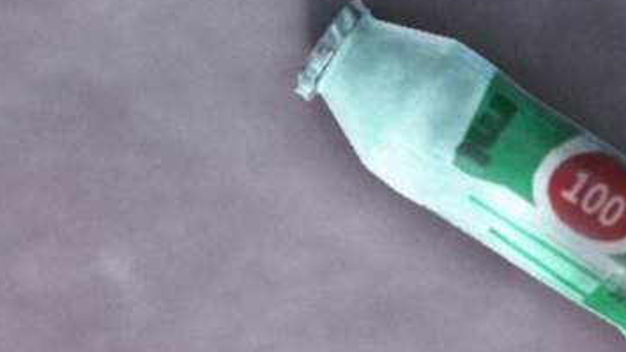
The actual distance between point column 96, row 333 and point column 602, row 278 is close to 12 centimeters.
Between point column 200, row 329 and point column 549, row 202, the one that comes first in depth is point column 549, row 202.
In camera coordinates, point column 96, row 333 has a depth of 23 centimeters.
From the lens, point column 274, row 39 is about 24 centimeters away.
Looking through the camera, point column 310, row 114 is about 24 centimeters away.
